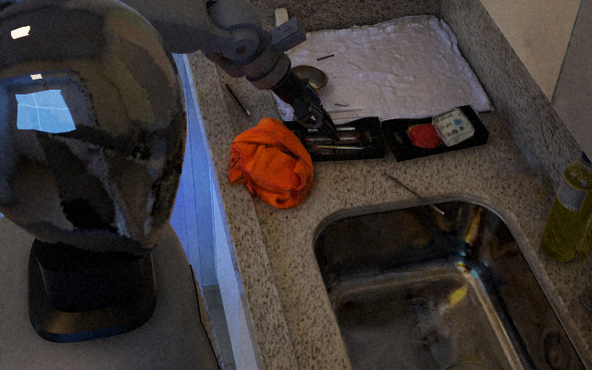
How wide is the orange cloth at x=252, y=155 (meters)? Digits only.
0.15

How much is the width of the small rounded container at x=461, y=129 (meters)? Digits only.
0.06

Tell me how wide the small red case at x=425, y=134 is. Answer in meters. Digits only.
0.05

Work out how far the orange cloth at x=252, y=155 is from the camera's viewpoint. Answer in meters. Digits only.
1.45

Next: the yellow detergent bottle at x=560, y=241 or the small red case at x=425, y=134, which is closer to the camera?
yellow detergent bottle

